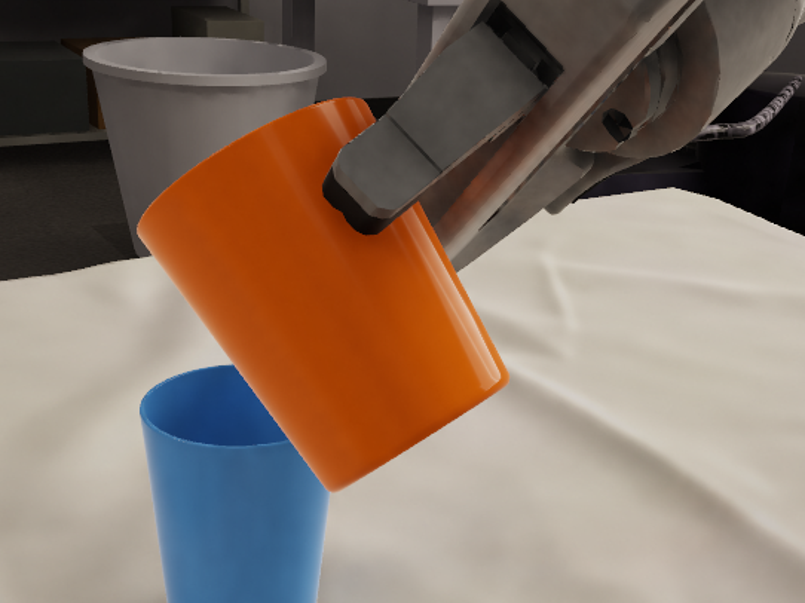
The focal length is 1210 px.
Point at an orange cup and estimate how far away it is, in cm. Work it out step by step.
Position in the image: (358, 383)
Opposite edges: (234, 141), (423, 439)
Apparent span = √((423 - 234)² + (439 - 141)²) = 353 px
Actual span ≈ 7.8 cm
Depth = focal length · actual span / apparent span = 1210 · 7.8 / 353 = 26.7 cm
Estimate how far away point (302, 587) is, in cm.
40.3
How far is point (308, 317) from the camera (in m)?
0.270
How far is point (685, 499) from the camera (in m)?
0.528
